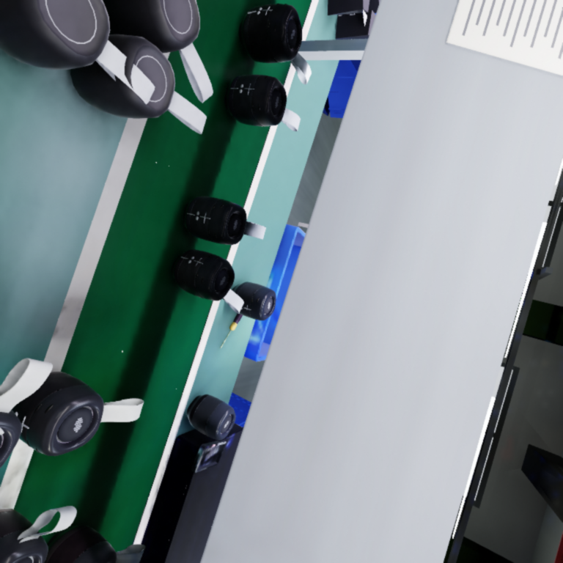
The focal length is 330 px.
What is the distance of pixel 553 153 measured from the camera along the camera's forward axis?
0.572 m

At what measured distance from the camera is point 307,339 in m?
0.568

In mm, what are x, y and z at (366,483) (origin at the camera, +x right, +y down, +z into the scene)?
(143, 337, 554)

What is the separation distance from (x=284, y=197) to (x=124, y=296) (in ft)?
2.538

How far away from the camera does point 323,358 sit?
0.566m

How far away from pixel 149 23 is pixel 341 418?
2.332 feet

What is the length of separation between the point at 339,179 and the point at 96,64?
1.375 ft

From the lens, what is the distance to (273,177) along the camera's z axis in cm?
121.5

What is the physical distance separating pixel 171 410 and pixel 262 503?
58.8 cm

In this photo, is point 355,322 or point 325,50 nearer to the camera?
point 355,322

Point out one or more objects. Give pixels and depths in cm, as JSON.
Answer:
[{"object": "speaker", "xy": [220, 424], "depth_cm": 106.3}]

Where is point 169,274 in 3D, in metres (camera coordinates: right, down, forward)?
(-0.298, -0.019, 0.884)

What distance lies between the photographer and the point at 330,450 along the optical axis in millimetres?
558

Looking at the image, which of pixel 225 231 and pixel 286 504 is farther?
pixel 225 231

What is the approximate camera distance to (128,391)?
0.866 m

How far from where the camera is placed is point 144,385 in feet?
3.000

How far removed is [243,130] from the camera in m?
0.994

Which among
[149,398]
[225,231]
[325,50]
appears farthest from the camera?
[325,50]
